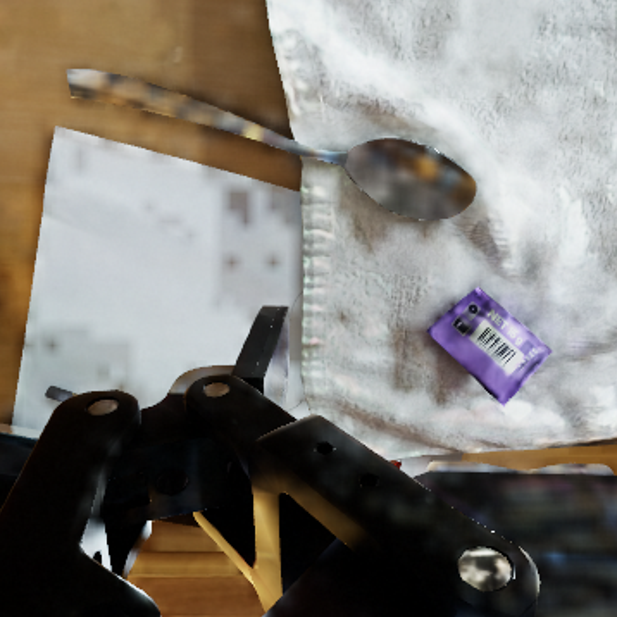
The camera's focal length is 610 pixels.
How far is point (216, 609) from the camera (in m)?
0.420
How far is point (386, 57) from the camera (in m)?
0.294
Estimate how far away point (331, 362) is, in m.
0.366
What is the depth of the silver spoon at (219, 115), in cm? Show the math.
Physical size ≈ 20.5 cm
Opposite edges: (79, 69), (473, 200)
Size in the image = √((473 − 79)² + (200 − 69)²) = 415 px
Depth = focal length × physical size ÷ size in the image = 610 × 20.5 ÷ 415 = 30.1 cm
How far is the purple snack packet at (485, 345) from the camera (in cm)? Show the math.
Physical size ≈ 4.2 cm
Opposite edges: (464, 368), (514, 317)
Size in the image = √((514 − 464)² + (368 − 317)²) = 71 px
Depth = focal length × physical size ÷ size in the image = 610 × 4.2 ÷ 71 = 36.1 cm
